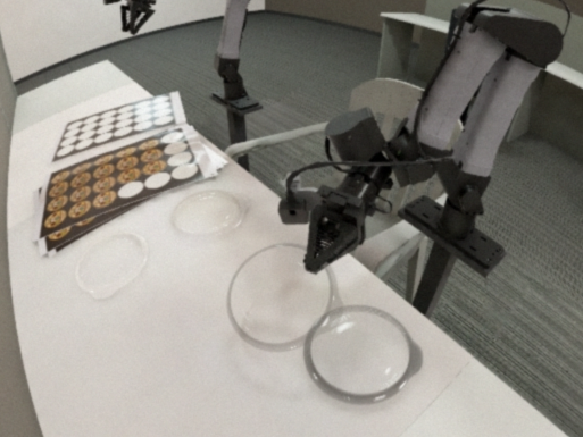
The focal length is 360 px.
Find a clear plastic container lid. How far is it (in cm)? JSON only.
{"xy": [223, 213], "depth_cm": 65.8}
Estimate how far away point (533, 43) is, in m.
0.355
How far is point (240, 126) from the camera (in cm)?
108.5
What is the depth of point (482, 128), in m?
0.473
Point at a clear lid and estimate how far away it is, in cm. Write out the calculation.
Position in the image: (299, 305)
Opposite edges: (230, 323), (333, 271)
Apparent size = √((333 - 230)² + (323 - 271)²) = 115 px
True size ≈ 15.4 cm
Depth = focal length × true size / apparent size = 360 × 15.4 / 115 = 48.2 cm
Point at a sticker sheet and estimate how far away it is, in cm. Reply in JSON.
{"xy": [56, 196], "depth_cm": 68.2}
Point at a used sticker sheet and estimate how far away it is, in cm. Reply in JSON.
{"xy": [124, 115], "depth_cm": 99.6}
